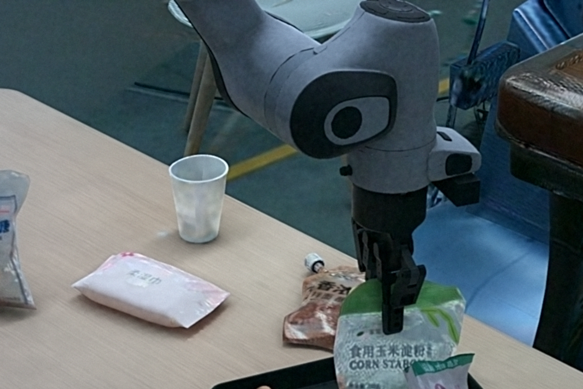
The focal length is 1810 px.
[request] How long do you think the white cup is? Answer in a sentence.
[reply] The maximum extent of the white cup is roughly 0.11 m.
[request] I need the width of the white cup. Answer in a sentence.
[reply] In reality, the white cup is 0.06 m wide.
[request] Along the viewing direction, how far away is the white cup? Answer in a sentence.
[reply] The estimated depth of the white cup from the camera is 2.32 m.
